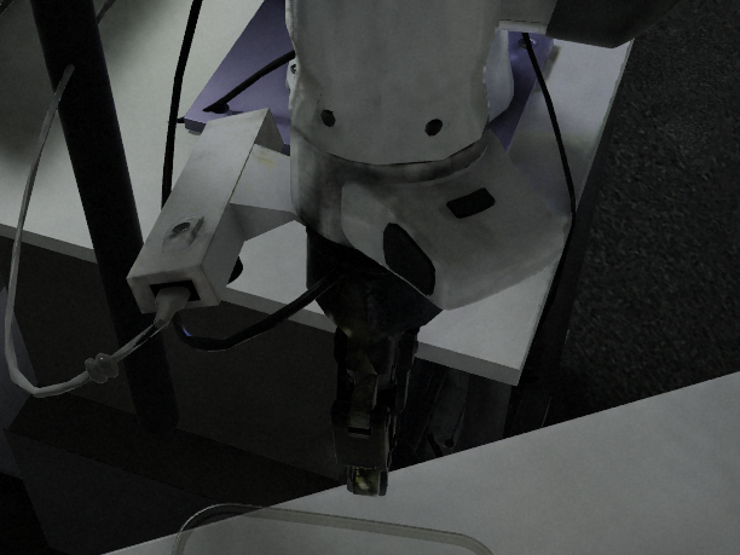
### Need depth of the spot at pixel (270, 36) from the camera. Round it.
About 124 cm.

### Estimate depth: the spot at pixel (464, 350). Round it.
Looks like 100 cm.

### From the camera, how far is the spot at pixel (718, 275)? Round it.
It's roughly 205 cm from the lens.

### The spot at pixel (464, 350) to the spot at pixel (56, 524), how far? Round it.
Close to 76 cm.

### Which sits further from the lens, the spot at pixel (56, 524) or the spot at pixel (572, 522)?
Probably the spot at pixel (56, 524).

